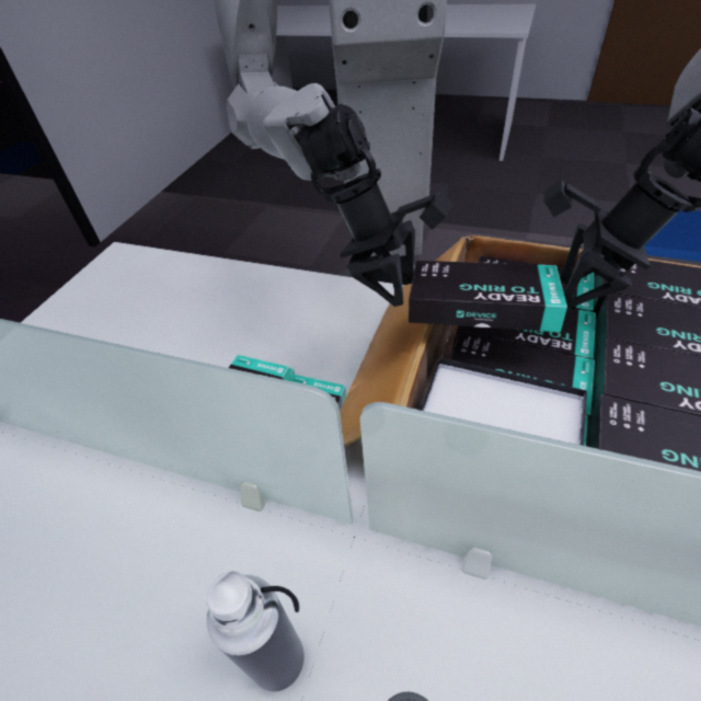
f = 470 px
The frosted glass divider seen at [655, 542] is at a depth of 49.4 cm.
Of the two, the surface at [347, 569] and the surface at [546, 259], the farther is the surface at [546, 259].
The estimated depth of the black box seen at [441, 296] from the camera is 62.8 cm.
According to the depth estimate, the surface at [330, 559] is 68.3 cm from the camera.
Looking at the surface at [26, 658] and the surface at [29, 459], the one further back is the surface at [29, 459].
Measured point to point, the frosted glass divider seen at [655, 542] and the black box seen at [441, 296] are 36.1 cm apart.
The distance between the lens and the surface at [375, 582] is 65.8 cm.
